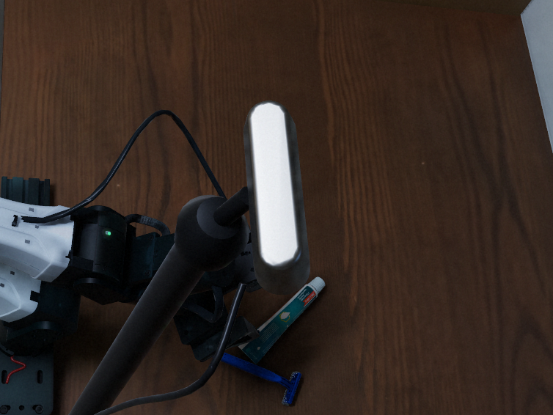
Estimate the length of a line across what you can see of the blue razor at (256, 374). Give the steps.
True span ≈ 8.4 cm
Endpoints: (231, 365), (296, 388)
Apparent span = √((296 - 231)² + (388 - 365)²) = 69 px
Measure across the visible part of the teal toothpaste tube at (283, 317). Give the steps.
True span ≈ 12.7 cm
Endpoints: (246, 355), (314, 287)
Apparent span = √((314 - 246)² + (355 - 287)²) = 96 px
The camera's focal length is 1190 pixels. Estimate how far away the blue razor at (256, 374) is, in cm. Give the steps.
Distance = focal length × true span / apparent span = 1190 × 8.4 / 69 = 144.9 cm
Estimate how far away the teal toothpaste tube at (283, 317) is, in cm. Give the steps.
Distance = focal length × true span / apparent span = 1190 × 12.7 / 96 = 157.4 cm
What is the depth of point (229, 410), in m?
1.420
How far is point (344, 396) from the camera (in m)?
1.470
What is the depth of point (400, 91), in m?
1.742
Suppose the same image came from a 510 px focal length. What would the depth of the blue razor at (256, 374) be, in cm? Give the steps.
Distance = focal length × true span / apparent span = 510 × 8.4 / 69 = 62.1 cm
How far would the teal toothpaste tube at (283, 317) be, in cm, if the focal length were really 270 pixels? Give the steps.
Distance = focal length × true span / apparent span = 270 × 12.7 / 96 = 35.7 cm
